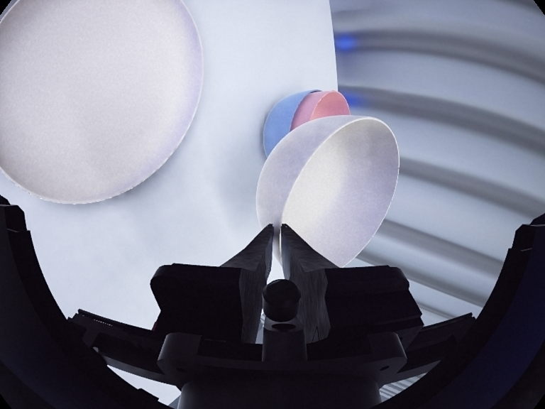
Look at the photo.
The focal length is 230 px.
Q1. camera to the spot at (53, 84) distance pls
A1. 0.101 meters.

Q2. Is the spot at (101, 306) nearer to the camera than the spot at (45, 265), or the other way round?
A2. The spot at (45, 265).

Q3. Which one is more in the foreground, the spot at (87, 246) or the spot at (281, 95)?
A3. The spot at (87, 246).

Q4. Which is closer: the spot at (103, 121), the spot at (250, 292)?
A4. The spot at (250, 292).

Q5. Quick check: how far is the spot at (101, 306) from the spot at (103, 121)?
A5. 0.193 meters.

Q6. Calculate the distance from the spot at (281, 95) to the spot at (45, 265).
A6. 0.366 meters.

